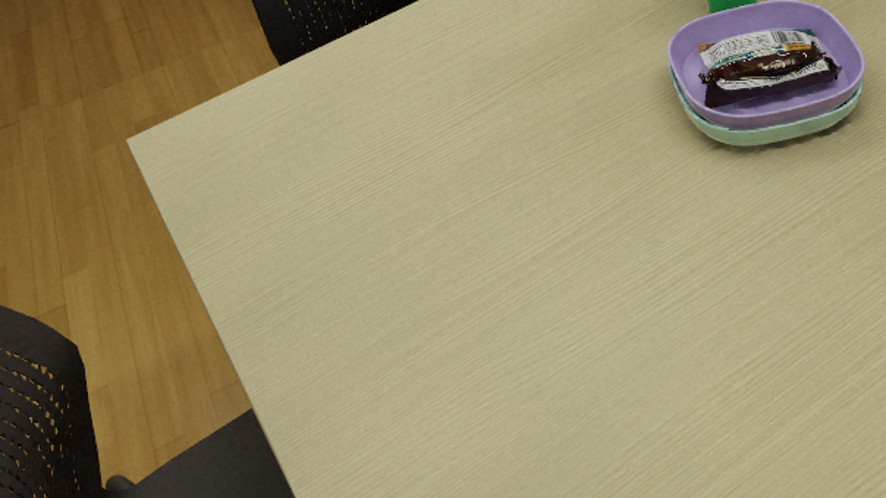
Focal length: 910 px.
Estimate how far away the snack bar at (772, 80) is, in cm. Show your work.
True span ≈ 13.8 cm
Opposite edges: (705, 94), (841, 67)
Span in the image = √((841 − 705)² + (94 − 67)²) = 139 px
Distance = focal length × true span / span in the image = 910 × 13.8 / 139 = 90.3 cm
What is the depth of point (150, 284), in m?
1.935
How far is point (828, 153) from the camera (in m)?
0.888
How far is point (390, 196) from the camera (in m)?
0.949
